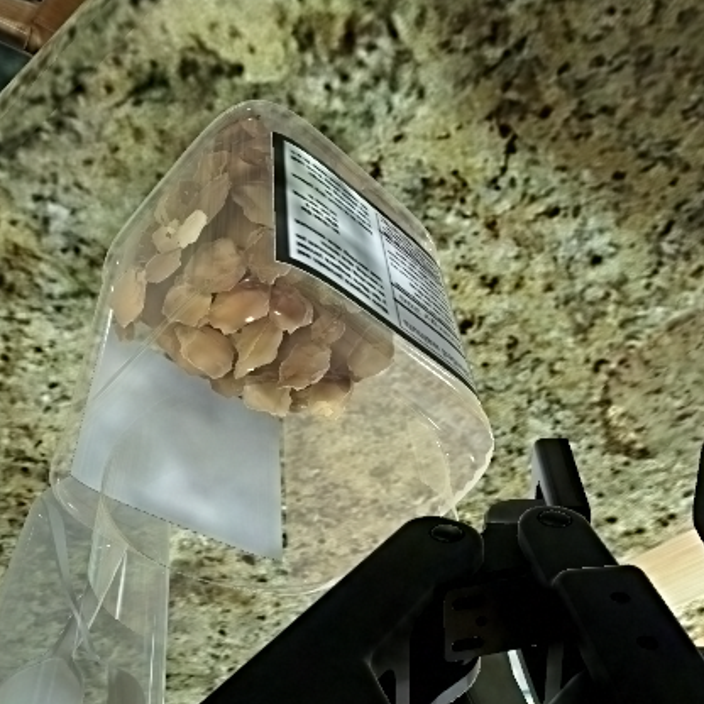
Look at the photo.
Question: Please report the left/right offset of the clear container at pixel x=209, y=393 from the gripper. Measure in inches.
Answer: My estimate is 4 in left.

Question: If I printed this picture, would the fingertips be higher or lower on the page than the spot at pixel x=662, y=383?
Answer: The fingertips are lower in the picture.

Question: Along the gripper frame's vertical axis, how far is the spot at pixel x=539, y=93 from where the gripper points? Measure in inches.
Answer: Move the gripper 4 in up.

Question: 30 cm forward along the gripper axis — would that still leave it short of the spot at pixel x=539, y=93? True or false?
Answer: false

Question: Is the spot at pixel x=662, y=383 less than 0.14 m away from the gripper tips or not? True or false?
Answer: false

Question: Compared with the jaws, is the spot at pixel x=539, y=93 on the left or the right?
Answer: left

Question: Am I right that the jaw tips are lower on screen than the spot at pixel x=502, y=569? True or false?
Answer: False.

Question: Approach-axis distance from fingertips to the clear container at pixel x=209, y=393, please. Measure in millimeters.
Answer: Approx. 22 mm.

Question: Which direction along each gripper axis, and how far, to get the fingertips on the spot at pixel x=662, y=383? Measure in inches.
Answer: Go 3 in right, 2 in down and 11 in forward.

